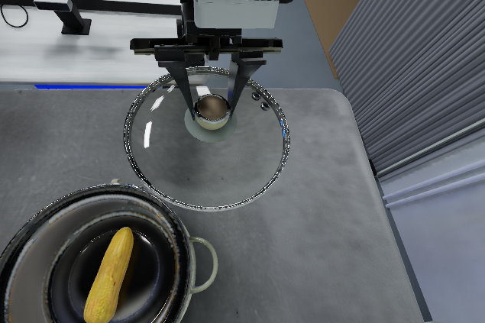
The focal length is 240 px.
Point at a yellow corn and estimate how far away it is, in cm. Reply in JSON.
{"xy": [105, 302], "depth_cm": 32.8}
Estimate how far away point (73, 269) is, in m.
0.37
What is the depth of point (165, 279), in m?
0.39
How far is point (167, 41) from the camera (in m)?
0.26
